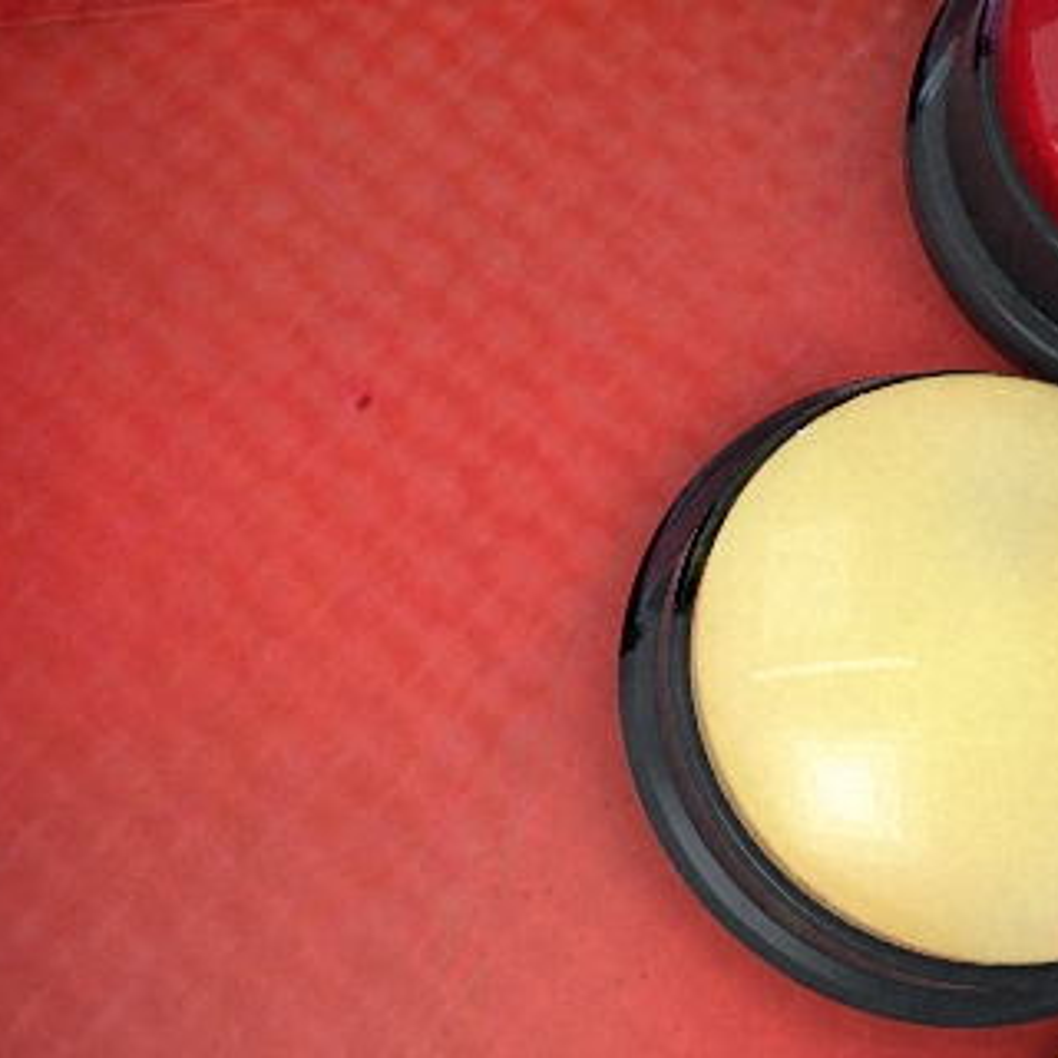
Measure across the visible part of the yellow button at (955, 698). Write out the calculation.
Real span: about 8.2 cm
Edges: (955, 370), (955, 1028)
Span in pixels = 1028 - 370 = 658 px
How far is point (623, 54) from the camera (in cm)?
23.9
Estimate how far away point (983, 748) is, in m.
0.17
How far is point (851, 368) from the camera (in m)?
0.23
